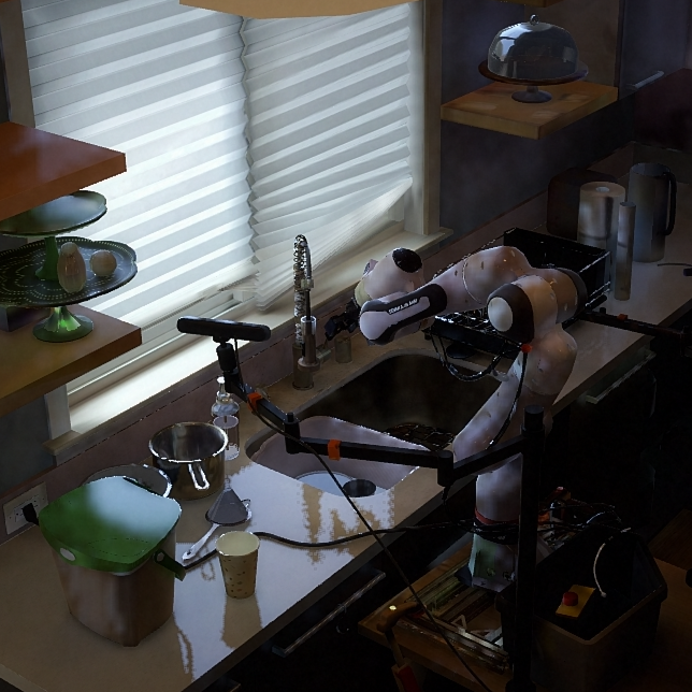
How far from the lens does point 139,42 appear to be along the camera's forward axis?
306.3cm

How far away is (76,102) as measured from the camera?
2958mm

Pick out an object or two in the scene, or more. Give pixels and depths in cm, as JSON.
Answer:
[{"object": "paper cup", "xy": [231, 551], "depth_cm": 288.8}, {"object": "faucet", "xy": [307, 346], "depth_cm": 334.1}, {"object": "compost bin", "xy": [97, 561], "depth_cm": 262.7}]

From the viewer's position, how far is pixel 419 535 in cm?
321.3

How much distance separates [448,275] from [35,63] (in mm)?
921

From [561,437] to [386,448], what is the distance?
1289mm

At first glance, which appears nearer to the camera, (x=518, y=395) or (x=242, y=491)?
(x=518, y=395)

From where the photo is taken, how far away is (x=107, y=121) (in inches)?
119.91

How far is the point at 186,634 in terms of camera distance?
2.769 m

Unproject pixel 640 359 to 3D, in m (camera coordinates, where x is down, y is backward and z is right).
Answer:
(0.037, -3.944, 0.805)

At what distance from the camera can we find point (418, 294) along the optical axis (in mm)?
2955

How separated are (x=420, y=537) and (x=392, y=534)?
0.508ft

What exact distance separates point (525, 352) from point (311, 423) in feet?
3.019

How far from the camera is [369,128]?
381.5 centimetres

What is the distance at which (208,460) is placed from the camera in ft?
10.346

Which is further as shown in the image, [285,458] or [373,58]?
[373,58]

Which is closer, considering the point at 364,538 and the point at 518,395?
the point at 518,395

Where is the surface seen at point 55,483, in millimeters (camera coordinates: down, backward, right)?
(296, -3128, -627)
